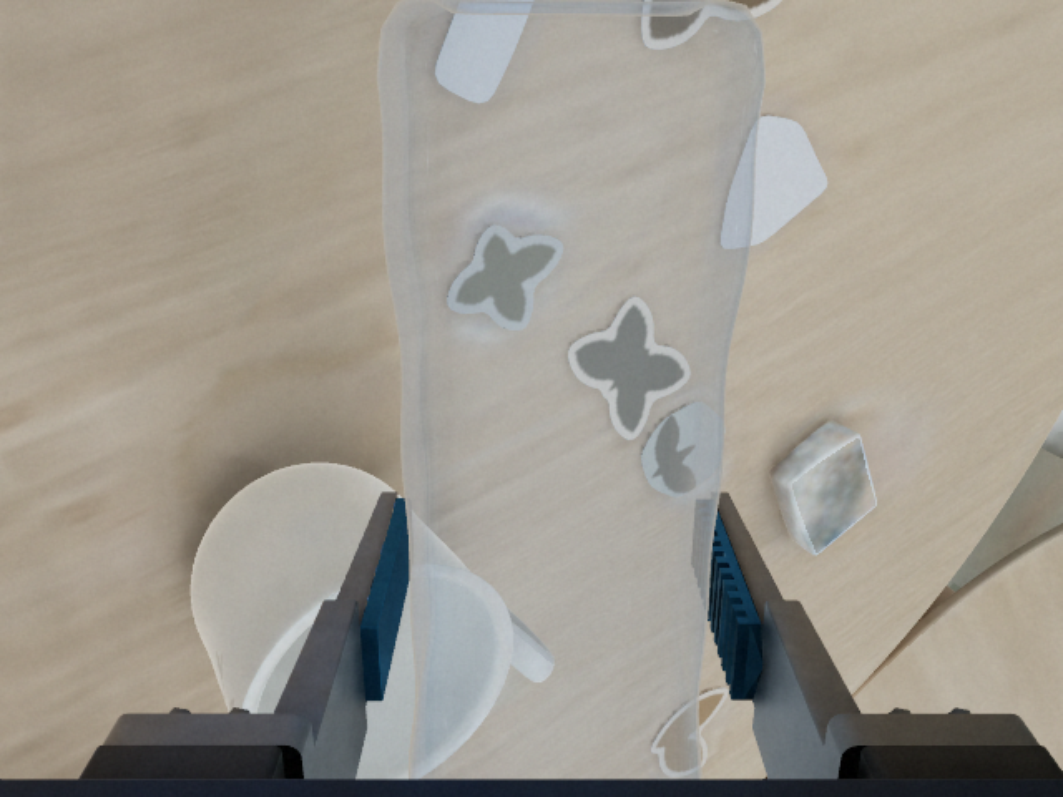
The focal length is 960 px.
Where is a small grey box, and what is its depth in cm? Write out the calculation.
Pixel: (834, 493)
Edges: (784, 519), (865, 452)
Span in pixels = sqrt((865 - 784)^2 + (519 - 452)^2) = 105 px
Real span ≈ 5.9 cm
Depth = focal length * real span / span in pixels = 960 * 5.9 / 105 = 53.9 cm
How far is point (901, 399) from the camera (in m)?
0.57
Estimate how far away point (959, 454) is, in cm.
63.4
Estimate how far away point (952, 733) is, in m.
0.12
